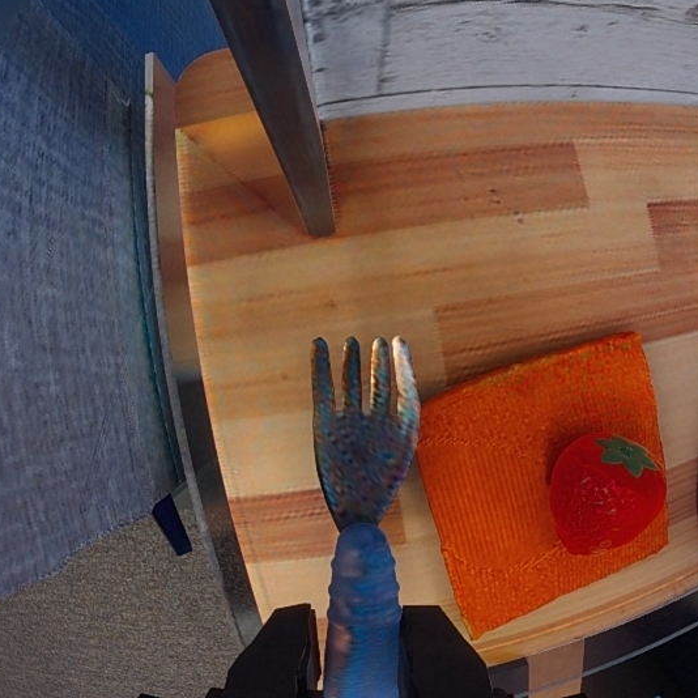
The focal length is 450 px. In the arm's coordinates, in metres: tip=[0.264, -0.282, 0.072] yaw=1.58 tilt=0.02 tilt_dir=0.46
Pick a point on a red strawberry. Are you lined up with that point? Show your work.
Red strawberry: pixel (591, 522)
Where the gripper would land: (361, 554)
Error right in the picture ≈ 0.071 m
Error up in the picture ≈ 0.026 m
Picture right, in the arm's axes = (cos(yaw), sin(yaw)) = (cos(1.58), sin(1.58)) = (-0.009, 1.000)
Picture up, in the arm's axes = (-sin(yaw), cos(yaw)) = (-1.000, -0.009)
Move = error right · picture right + error up · picture up = 0.071 · (-0.009, 1.000) + 0.026 · (-1.000, -0.009) = (-0.027, 0.071) m
Goal = tip + move = (0.264, -0.282) + (-0.027, 0.071) = (0.237, -0.211) m
Distance to move = √((-0.027)² + 0.071²) = 0.076 m
Lined up (within 0.02 m)? 0.076 ≥ 0.02, so no
